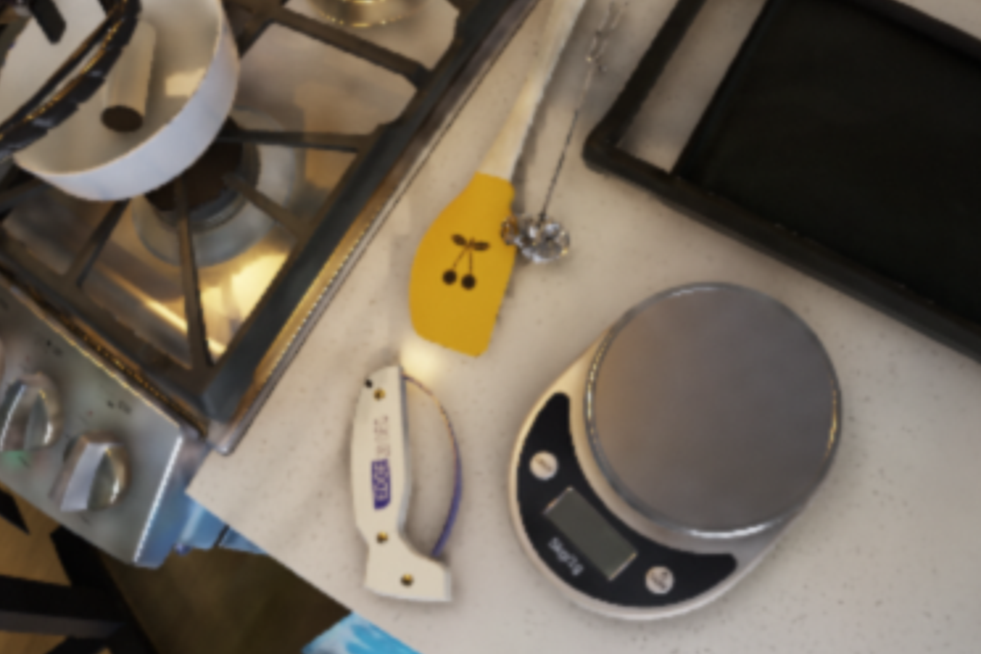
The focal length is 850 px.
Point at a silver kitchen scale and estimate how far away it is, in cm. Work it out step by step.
Location: (721, 396)
Edge pixels: (545, 580), (804, 321)
Size in the image = sqrt((804 - 545)**2 + (580 - 321)**2) = 366 px
Physical size ~ 20.2 cm
Distance from the camera = focal length * physical size / size in the image = 850 * 20.2 / 366 = 46.9 cm
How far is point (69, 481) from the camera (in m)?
0.454
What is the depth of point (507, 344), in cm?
51.5
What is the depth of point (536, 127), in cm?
57.4
